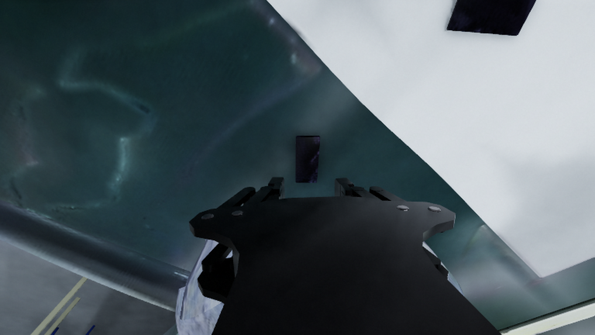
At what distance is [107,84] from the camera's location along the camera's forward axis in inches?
4.98

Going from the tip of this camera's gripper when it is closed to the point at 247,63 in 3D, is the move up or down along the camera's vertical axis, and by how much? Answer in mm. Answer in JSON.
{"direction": "up", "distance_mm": 77}

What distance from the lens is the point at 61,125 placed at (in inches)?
5.49

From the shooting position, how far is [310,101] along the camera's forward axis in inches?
5.25

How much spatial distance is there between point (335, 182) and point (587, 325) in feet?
1.77

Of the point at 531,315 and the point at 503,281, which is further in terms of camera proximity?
the point at 531,315

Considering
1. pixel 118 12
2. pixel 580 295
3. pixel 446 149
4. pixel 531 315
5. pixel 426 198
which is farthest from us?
pixel 531 315

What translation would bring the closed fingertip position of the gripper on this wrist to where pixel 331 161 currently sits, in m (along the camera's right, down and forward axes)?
(0.018, -0.020, 0.015)

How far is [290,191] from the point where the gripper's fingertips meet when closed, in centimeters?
3.3

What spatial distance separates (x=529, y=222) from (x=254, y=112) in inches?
10.79

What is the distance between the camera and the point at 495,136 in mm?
147

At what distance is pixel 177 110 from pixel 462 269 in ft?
1.09

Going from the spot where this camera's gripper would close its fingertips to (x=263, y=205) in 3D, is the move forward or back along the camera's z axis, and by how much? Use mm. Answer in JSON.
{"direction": "back", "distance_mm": 61}

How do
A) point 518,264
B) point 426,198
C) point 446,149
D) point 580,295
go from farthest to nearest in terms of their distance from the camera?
point 580,295, point 518,264, point 426,198, point 446,149

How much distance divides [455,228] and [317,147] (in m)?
0.17

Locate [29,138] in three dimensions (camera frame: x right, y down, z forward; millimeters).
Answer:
(-191, -21, 144)

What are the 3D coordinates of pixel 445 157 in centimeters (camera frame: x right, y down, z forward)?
(11.5, -0.7, 15.6)

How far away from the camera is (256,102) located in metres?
0.13

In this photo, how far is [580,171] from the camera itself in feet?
0.54

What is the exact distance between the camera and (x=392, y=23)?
0.365 ft

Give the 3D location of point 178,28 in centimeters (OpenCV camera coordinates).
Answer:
(-6.6, -7.7, 11.2)

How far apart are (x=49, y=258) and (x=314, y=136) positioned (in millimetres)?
267

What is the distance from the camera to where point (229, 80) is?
126 mm

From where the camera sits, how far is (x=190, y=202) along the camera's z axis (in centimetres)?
17.7

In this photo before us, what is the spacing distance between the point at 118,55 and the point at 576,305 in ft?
1.91

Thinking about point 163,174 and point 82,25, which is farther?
point 163,174
